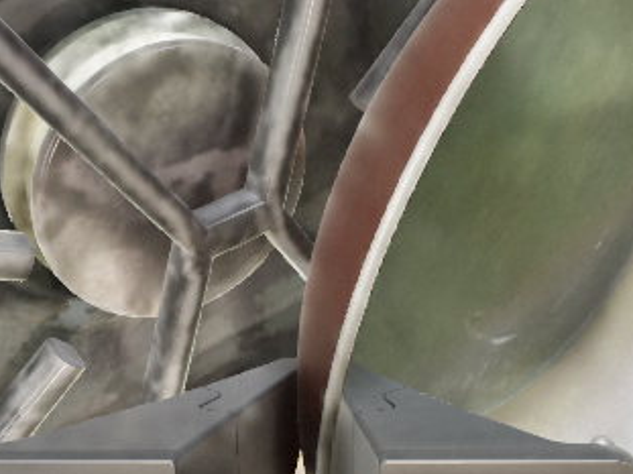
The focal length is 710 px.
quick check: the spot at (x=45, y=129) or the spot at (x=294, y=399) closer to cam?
The spot at (x=294, y=399).
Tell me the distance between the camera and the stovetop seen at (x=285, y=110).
Approx. 18.1cm.
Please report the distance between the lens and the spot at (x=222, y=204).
Approx. 19.1cm.
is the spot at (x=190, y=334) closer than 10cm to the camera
No.
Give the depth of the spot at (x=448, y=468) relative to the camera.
Approx. 7.0cm.
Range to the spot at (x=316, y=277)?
Approx. 11.5cm.
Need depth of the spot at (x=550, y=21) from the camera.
Approx. 15.7cm.
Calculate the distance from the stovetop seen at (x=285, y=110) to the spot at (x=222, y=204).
Approx. 3.1cm.
